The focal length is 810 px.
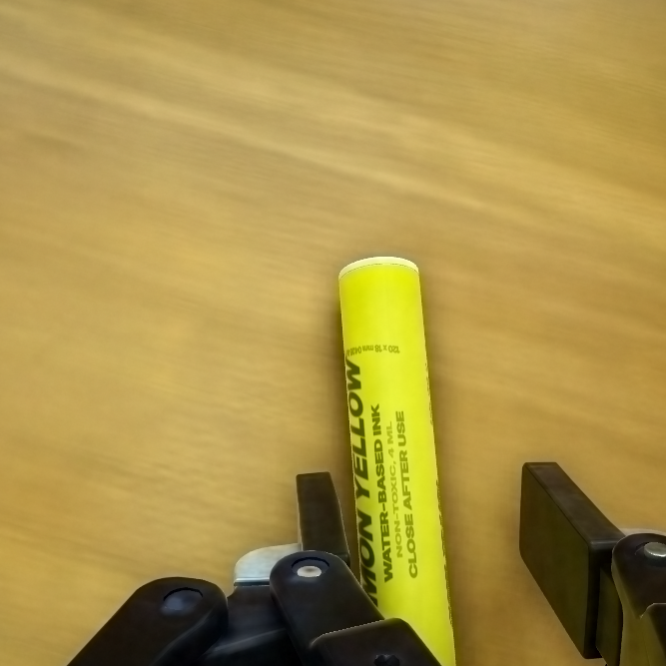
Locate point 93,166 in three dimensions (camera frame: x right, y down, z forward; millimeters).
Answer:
(-60, -42, 200)

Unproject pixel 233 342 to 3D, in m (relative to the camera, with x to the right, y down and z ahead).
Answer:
(-0.023, 0.002, 0.188)

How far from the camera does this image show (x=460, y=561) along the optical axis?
17.5 cm

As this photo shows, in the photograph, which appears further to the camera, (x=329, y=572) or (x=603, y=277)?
(x=603, y=277)

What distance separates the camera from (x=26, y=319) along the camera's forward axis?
185 mm

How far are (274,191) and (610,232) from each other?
86mm

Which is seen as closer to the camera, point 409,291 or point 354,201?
point 409,291

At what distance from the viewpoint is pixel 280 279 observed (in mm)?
194

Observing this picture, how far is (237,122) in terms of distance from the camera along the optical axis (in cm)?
20.8

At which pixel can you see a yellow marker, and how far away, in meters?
[379, 445], 0.164 meters

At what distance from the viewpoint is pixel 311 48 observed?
218 mm

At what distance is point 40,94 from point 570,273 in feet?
0.465

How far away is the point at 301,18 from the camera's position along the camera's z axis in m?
0.221

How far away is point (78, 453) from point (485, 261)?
0.106 metres

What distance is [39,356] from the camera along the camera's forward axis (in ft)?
0.599

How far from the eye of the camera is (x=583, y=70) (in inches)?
8.77

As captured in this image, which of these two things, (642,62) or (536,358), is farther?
(642,62)

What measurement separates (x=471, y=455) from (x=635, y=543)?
0.059 meters
